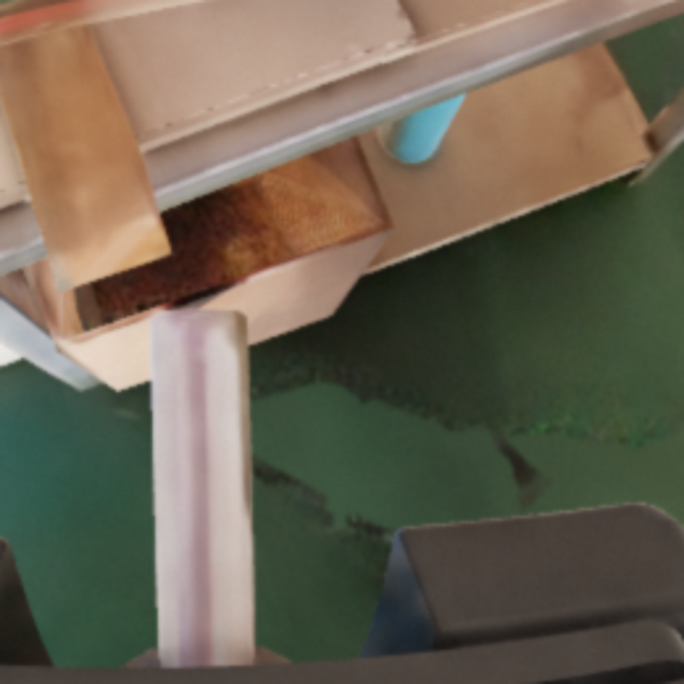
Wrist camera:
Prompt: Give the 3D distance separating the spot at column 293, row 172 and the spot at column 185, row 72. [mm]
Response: roughly 321 millimeters

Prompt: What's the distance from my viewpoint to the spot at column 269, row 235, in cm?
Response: About 86.8 centimeters.

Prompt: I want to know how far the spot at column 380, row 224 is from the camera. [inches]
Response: 23.1 inches.

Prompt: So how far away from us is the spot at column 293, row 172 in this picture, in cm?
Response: It's about 72.2 centimeters away.

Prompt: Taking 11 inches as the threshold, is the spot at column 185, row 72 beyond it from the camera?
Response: yes

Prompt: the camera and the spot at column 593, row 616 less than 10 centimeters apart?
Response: yes

